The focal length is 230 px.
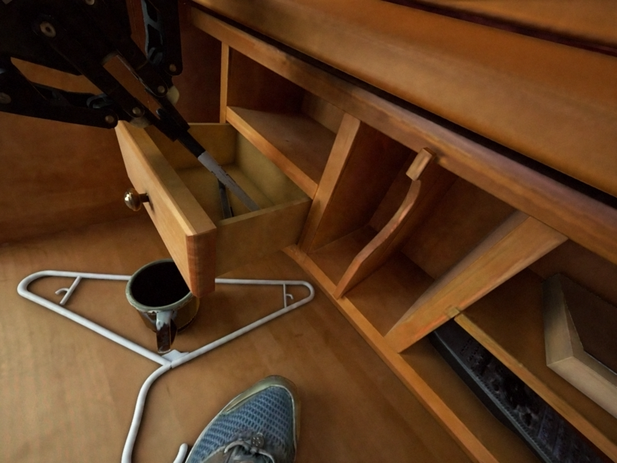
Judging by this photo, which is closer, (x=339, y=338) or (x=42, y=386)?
(x=42, y=386)

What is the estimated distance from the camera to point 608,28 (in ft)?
0.235

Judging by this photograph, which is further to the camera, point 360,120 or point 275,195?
point 275,195

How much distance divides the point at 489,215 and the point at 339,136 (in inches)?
7.34

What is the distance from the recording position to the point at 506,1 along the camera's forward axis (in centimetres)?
8.5

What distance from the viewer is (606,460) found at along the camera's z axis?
0.196 m

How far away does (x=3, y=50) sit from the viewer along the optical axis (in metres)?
0.114

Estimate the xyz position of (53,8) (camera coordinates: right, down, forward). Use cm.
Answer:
(-13.1, -11.5, 11.7)

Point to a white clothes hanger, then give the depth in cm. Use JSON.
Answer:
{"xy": [168, 362], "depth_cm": 28.5}

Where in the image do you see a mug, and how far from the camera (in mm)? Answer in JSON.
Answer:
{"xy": [156, 305], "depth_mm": 327}

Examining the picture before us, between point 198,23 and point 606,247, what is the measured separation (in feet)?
1.453

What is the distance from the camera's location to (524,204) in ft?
0.395

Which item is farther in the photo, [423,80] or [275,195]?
[275,195]

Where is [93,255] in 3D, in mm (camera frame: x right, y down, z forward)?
(-345, 39, 364)

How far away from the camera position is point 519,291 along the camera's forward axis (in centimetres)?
19.8

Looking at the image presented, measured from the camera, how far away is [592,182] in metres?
0.064

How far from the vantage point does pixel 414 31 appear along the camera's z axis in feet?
0.297

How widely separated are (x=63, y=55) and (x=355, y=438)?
440 millimetres

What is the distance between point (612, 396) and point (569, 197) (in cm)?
12.3
